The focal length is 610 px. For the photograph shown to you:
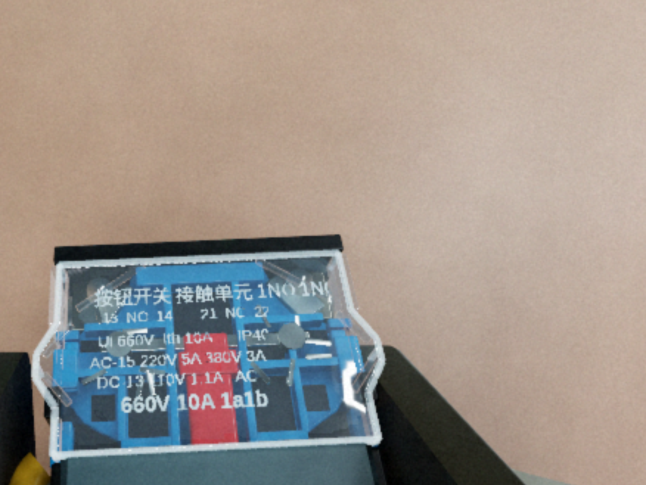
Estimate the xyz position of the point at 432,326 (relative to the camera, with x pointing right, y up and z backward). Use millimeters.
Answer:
(20, -18, -139)

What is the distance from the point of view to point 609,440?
0.450 feet

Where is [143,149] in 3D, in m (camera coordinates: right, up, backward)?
(-0.044, 0.022, -0.141)

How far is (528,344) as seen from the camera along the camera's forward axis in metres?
0.143

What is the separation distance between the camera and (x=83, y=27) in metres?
0.154

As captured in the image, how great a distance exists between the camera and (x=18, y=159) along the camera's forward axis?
5.14 inches

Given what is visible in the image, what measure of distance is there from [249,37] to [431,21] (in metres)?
0.051

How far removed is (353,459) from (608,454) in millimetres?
90

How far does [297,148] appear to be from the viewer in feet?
0.500

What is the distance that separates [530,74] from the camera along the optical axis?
18.3 cm

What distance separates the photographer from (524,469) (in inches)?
5.09

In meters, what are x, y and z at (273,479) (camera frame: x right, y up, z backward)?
(-0.005, -0.023, -0.060)

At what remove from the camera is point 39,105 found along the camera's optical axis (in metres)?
0.139

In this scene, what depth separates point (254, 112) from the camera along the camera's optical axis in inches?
6.08
